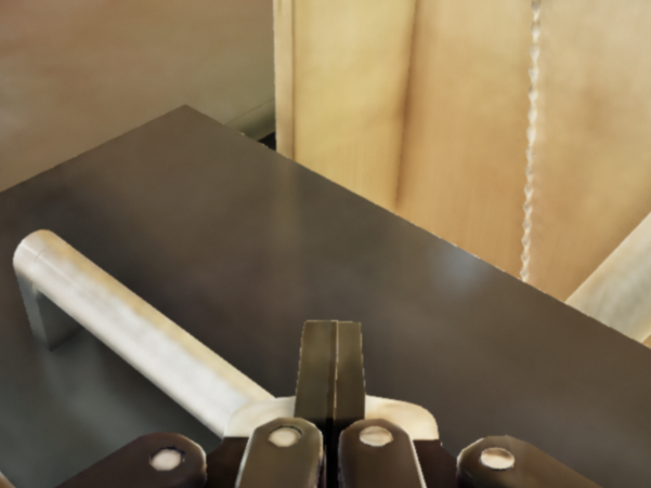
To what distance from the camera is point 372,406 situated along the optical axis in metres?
0.145

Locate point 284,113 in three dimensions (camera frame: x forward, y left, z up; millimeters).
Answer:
(345, 18, 57)

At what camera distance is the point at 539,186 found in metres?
0.377

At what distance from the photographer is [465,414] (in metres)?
0.216

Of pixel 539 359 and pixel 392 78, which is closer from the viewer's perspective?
pixel 539 359

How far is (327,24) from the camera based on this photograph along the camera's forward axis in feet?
1.086

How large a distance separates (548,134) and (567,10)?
0.191 ft

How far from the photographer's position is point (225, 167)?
304 mm

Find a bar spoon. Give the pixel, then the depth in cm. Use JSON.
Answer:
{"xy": [528, 187], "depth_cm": 37.8}

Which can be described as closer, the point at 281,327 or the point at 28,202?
the point at 281,327

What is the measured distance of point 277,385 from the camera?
22.2 centimetres

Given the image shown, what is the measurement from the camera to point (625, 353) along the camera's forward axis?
23.5 centimetres

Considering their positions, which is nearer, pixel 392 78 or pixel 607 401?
pixel 607 401

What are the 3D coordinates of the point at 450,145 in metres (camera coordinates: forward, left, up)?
(0.403, -0.063, 0.050)

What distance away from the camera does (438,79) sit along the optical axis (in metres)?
0.388

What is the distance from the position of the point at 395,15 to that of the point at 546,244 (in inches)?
5.24

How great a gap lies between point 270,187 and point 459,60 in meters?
0.133

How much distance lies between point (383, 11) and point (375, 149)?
0.075 meters
